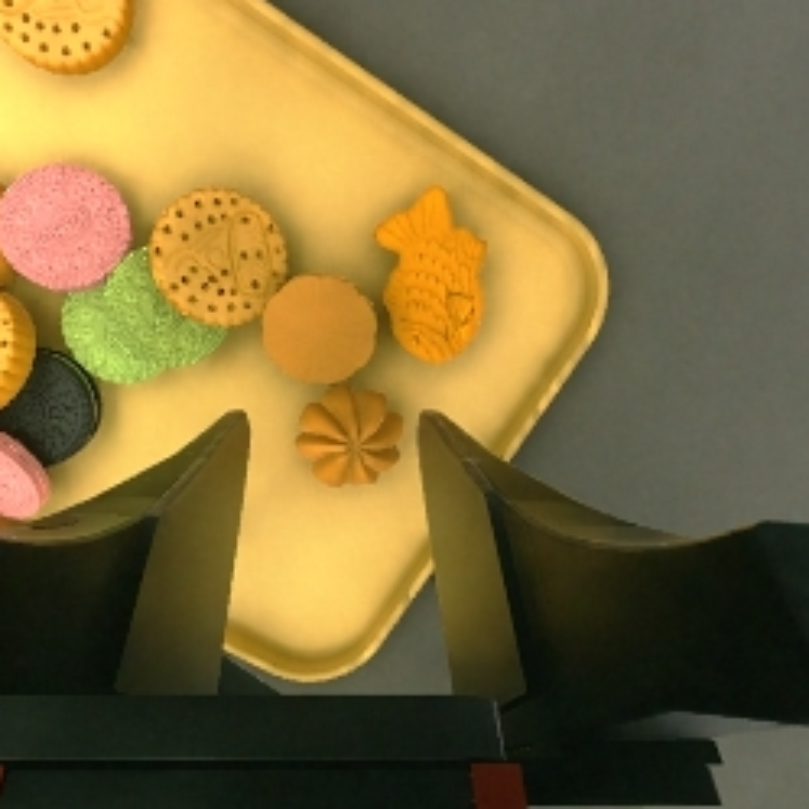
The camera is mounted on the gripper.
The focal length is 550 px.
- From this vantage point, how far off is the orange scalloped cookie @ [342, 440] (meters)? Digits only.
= 0.212
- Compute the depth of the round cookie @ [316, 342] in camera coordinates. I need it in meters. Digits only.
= 0.202
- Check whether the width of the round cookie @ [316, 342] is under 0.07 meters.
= yep
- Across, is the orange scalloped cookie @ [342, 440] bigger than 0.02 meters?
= yep
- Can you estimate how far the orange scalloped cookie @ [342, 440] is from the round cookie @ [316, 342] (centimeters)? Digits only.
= 3.9
